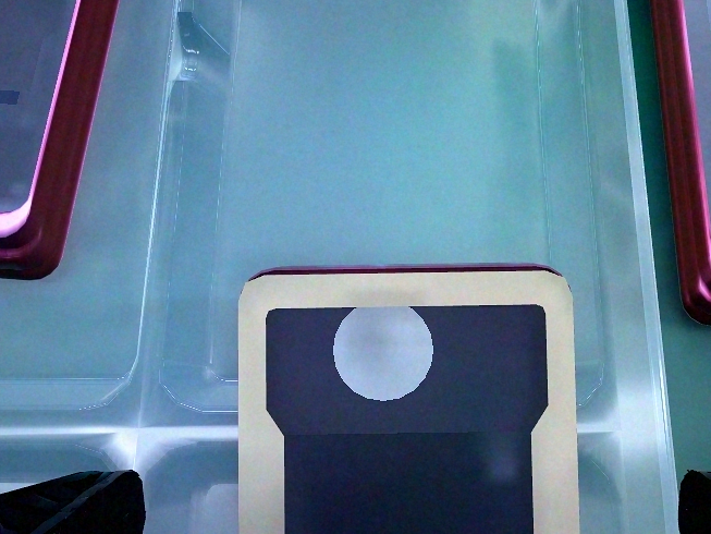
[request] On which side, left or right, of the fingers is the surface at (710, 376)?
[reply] right
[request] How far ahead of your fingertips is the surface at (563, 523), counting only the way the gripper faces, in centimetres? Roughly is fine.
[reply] 1 cm
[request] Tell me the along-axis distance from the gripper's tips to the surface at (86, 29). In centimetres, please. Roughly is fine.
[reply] 7 cm
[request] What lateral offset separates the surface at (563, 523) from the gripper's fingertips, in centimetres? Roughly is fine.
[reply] right: 2 cm
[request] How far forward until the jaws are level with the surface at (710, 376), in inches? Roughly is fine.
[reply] 2 in
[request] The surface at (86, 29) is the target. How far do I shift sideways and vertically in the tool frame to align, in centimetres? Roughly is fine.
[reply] left: 7 cm, then up: 6 cm
